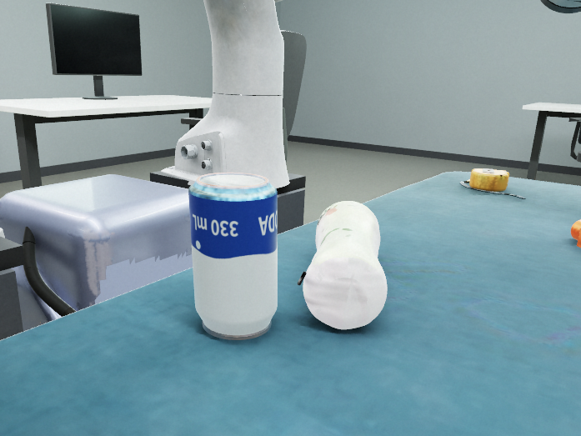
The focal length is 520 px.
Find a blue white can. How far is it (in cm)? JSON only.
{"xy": [251, 233], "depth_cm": 35.7}
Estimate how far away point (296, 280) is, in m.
0.500
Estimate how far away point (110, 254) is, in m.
0.597
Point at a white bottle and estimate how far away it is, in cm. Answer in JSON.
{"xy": [352, 300], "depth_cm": 38.9}
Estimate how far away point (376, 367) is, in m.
0.358
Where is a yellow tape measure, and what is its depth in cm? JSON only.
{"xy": [494, 179], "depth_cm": 89.8}
